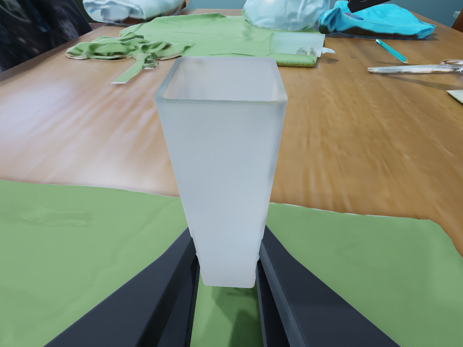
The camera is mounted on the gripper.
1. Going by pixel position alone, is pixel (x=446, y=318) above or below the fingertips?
In the image, pixel (x=446, y=318) is below the fingertips.
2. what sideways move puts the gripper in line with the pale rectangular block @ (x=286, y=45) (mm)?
Around 97 mm to the right.
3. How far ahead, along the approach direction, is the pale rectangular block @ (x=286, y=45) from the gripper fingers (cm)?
Roughly 37.3 cm ahead of the tips.
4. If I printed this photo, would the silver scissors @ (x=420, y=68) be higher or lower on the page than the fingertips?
The silver scissors @ (x=420, y=68) is higher in the photo.
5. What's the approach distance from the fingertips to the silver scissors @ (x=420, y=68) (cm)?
About 30.5 cm, forward only.
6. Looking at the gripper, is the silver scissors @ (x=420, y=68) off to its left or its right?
Hmm, right.
